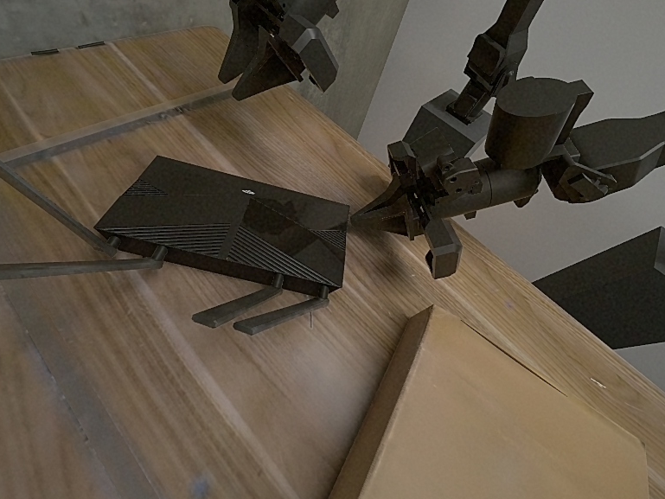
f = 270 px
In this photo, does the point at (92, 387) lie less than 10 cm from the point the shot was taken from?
No.
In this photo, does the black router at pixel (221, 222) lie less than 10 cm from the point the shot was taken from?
No.
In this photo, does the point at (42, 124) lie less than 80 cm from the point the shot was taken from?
Yes.
